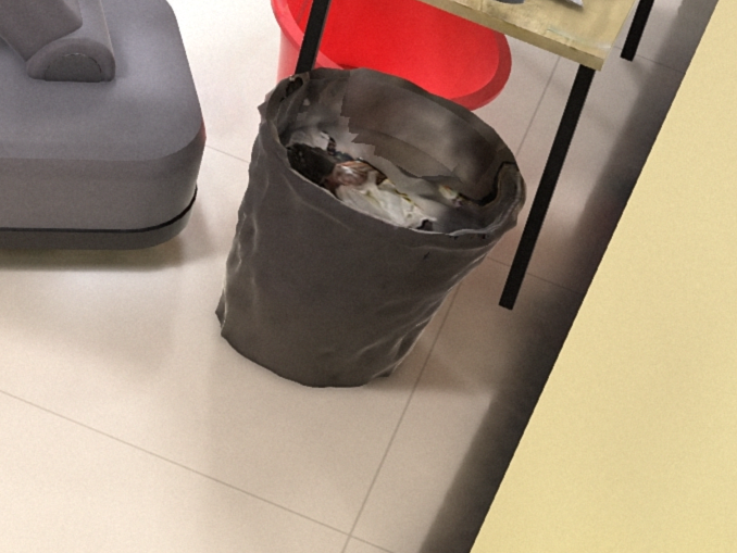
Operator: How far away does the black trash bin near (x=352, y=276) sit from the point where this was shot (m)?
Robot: 4.41 meters.
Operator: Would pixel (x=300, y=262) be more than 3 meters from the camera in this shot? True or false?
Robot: True.
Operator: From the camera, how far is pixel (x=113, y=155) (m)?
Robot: 4.56 meters.
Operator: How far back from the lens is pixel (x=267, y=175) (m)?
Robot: 4.39 meters.
